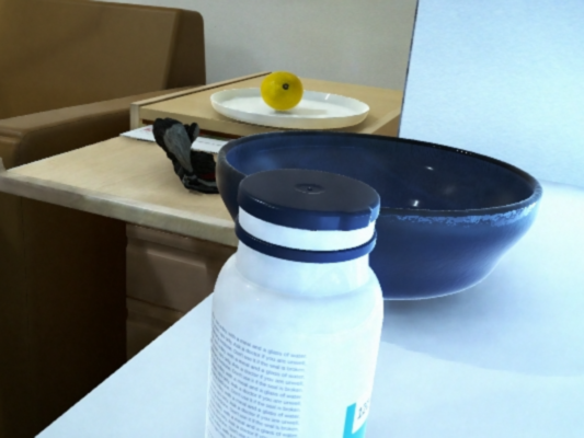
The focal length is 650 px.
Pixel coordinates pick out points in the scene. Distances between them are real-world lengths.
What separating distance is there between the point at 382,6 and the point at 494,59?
101.6 cm

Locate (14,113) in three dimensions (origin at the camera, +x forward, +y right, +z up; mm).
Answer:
(1631, -701, 267)

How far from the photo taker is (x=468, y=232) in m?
0.303

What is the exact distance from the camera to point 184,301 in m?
1.111

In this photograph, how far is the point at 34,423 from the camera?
1.133m

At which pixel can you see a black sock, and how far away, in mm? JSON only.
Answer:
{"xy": [178, 137], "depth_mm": 757}

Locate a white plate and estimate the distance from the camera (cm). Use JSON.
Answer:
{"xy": [238, 100], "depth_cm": 113.6}

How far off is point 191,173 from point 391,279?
508 millimetres

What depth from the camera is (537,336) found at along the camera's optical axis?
33.7cm

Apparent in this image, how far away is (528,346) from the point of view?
327mm

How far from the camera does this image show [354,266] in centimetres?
17.4

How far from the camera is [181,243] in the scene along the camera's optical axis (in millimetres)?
1077

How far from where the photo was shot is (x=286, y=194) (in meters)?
0.173

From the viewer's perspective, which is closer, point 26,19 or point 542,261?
point 542,261

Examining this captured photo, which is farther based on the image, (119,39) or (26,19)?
(26,19)

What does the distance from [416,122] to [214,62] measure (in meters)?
1.210

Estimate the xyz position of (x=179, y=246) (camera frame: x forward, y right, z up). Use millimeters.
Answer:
(1081, -188, -47)

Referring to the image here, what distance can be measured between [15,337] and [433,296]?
930mm

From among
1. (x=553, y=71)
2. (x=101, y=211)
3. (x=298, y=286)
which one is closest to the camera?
(x=298, y=286)
